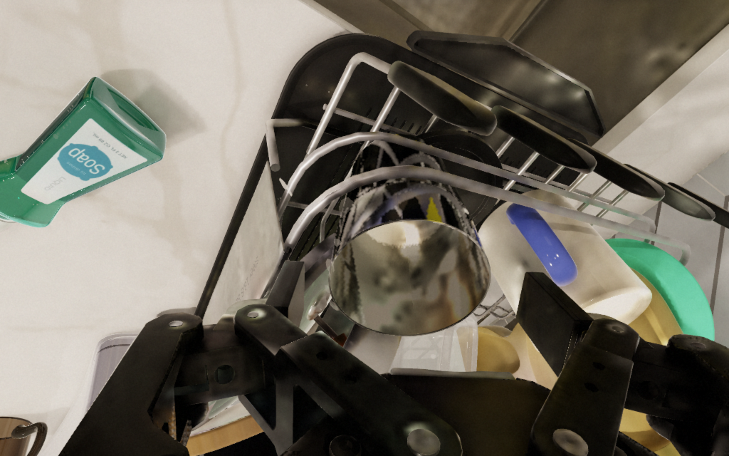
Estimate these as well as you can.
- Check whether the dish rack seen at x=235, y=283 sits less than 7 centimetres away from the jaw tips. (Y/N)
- N.
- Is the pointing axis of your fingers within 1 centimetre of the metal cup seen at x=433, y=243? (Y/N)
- N.
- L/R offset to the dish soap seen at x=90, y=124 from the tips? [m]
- It's 0.164 metres left.
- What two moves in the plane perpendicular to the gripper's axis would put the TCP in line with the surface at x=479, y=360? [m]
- You'd move 0.120 metres right and 0.215 metres down.
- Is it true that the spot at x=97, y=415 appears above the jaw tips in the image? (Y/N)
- N.
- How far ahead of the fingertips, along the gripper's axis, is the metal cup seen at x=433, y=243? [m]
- Something like 0.057 metres.
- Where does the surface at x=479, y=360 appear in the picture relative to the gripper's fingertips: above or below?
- The surface at x=479, y=360 appears below the gripper's fingertips in the picture.
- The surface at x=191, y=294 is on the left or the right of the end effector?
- Left, judging by the image.
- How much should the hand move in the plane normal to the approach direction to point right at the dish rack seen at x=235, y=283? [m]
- You'd move 0.093 metres left and 0.031 metres down.
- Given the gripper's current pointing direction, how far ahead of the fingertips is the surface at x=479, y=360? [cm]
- Something like 23.3 centimetres.
